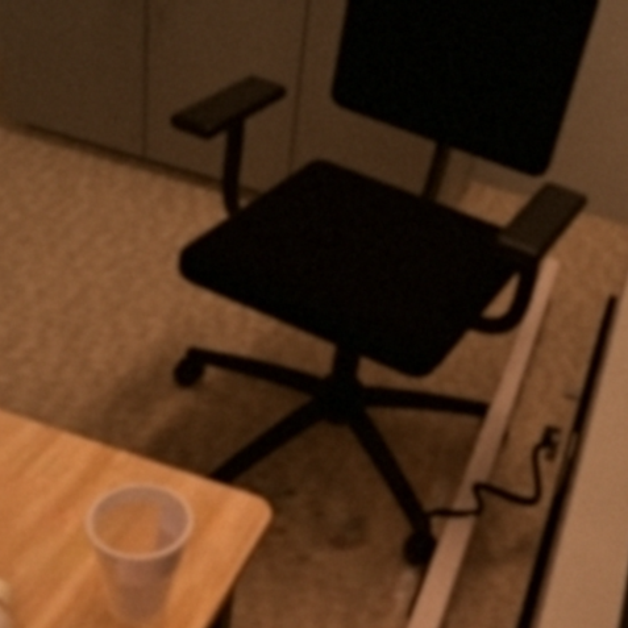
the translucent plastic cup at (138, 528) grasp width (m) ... 0.09
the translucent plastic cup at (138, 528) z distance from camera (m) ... 1.12
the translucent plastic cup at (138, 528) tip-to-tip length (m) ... 0.14
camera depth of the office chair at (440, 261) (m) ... 1.77
